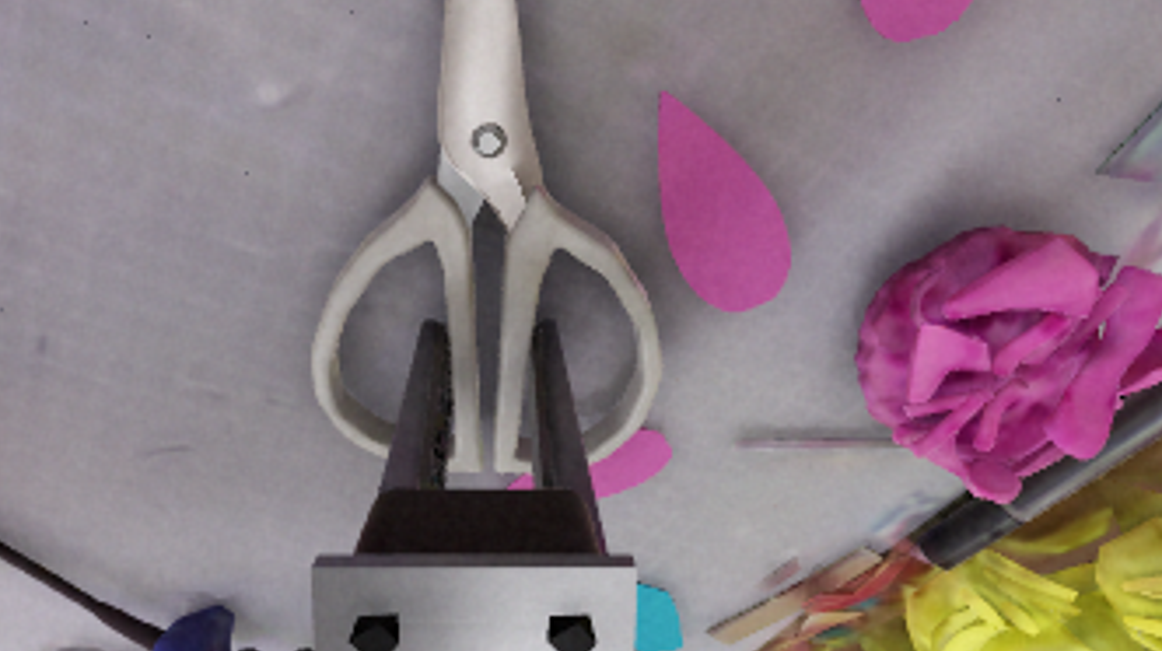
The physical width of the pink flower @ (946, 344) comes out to 5.8cm.
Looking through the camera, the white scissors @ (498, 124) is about 13.4cm away.
